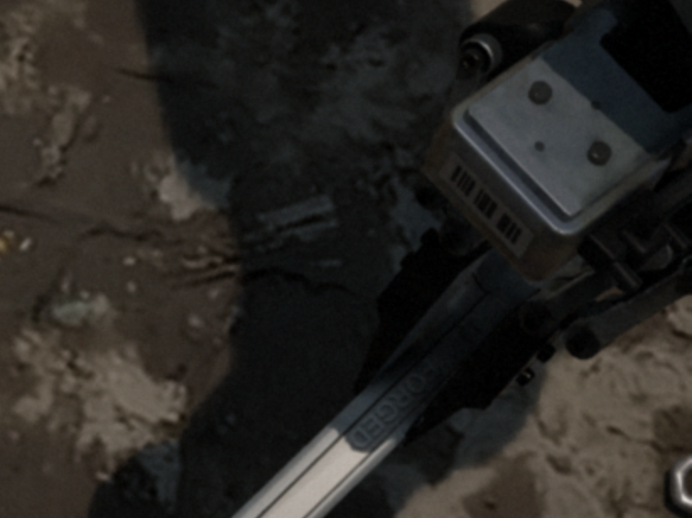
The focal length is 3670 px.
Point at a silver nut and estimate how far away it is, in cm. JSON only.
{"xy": [684, 500], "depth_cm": 125.4}
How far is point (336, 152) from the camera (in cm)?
128.9
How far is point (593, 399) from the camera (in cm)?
127.1
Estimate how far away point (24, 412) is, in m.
1.282
